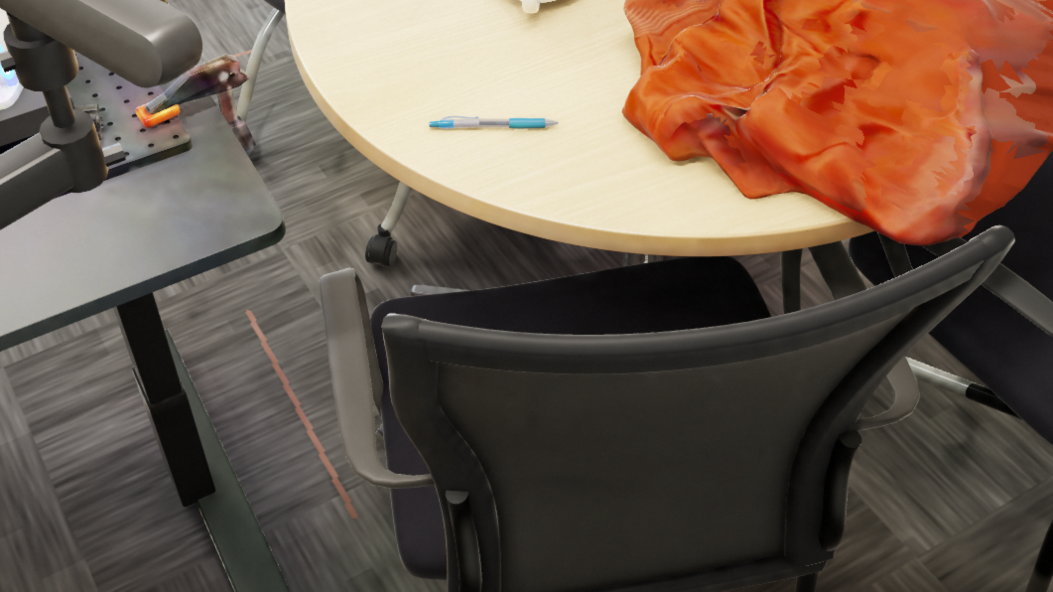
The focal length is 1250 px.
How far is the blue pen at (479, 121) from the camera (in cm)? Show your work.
Real size ≈ 13.6 cm
Edge pixels: (429, 121), (558, 123)
Apparent size = √((558 - 429)² + (123 - 121)²) = 129 px
Depth = focal length · real size / apparent size = 1250 · 13.6 / 129 = 131.8 cm
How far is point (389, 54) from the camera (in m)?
1.43
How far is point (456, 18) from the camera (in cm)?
147.2
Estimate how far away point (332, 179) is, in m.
2.31
